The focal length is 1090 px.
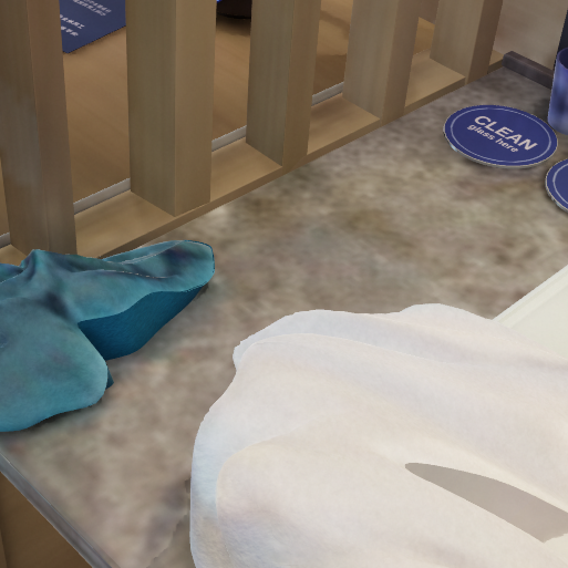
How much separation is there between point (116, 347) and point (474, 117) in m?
0.361

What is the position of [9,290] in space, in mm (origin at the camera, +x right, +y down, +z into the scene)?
(-143, 3, 564)

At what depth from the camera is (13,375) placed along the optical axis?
556 millimetres

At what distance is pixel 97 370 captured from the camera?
0.577 m

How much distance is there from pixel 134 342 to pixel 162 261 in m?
0.055

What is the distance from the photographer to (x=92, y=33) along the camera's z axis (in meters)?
0.890

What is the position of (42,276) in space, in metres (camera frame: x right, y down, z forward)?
(-0.126, -0.004, 0.569)

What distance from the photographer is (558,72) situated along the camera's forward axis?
0.798 metres

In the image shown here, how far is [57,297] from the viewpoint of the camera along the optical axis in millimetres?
572

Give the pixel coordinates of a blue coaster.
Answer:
[524, 142]

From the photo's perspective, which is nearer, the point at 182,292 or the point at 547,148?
the point at 182,292

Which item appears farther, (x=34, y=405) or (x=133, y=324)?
(x=133, y=324)

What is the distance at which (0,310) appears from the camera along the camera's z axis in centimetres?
55.7

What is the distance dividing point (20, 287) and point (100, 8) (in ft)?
1.410

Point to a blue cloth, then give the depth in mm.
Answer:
(89, 311), 580 mm

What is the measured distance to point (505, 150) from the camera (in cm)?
79.3

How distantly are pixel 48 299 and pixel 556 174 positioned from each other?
385 mm

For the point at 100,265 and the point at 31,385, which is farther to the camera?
the point at 100,265

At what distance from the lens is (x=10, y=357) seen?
55.7 cm
